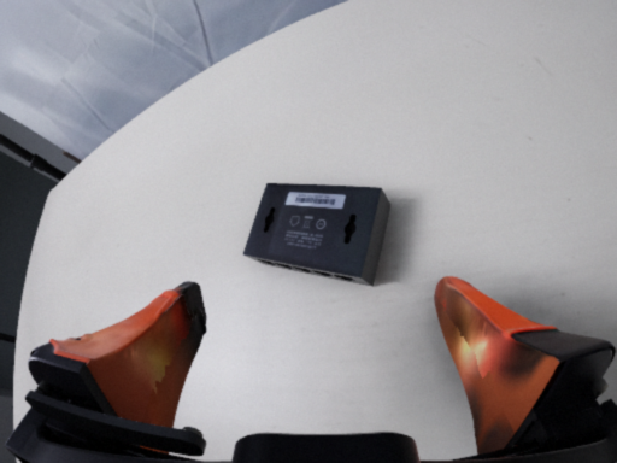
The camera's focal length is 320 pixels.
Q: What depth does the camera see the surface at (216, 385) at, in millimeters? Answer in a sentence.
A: The surface at (216, 385) sits 203 mm from the camera.
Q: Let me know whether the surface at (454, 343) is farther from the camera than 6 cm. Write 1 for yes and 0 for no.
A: 1
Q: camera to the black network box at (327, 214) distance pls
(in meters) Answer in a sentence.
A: The black network box at (327, 214) sits 0.184 m from the camera.
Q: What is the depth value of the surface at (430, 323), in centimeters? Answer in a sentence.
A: From the lens, the surface at (430, 323) is about 15.6 cm away.
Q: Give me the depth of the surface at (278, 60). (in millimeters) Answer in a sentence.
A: The surface at (278, 60) has a depth from the camera of 311 mm.
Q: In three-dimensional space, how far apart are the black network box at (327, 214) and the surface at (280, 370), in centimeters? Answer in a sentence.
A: The distance of the black network box at (327, 214) from the surface at (280, 370) is about 10.2 cm.
